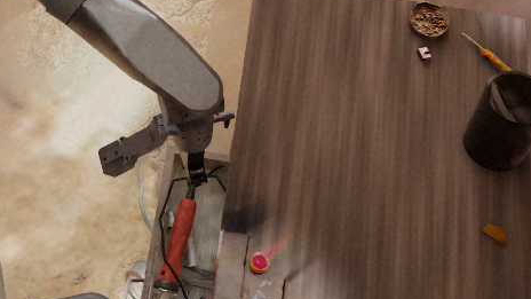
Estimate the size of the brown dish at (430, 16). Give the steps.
True span: about 7.6 cm
Edges: (410, 12), (447, 30)
Apparent span = sqrt((447 - 410)^2 + (30 - 12)^2) = 41 px
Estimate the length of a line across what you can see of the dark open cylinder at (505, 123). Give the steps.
True span: about 18.1 cm
Edges: (484, 167), (529, 75)
Apparent span = sqrt((529 - 484)^2 + (167 - 75)^2) = 102 px
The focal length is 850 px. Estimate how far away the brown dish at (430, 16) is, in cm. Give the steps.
Depth = focal length * true span / apparent span = 850 * 7.6 / 41 = 157.6 cm
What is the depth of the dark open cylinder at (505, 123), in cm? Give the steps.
Depth = focal length * true span / apparent span = 850 * 18.1 / 102 = 150.8 cm
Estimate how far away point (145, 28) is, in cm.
104.2
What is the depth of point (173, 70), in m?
1.050
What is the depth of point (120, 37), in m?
1.039
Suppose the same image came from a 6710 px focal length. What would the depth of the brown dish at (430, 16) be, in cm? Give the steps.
Depth = focal length * true span / apparent span = 6710 * 7.6 / 41 = 1243.8 cm
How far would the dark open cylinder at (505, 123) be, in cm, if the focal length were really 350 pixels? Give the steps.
Depth = focal length * true span / apparent span = 350 * 18.1 / 102 = 62.1 cm
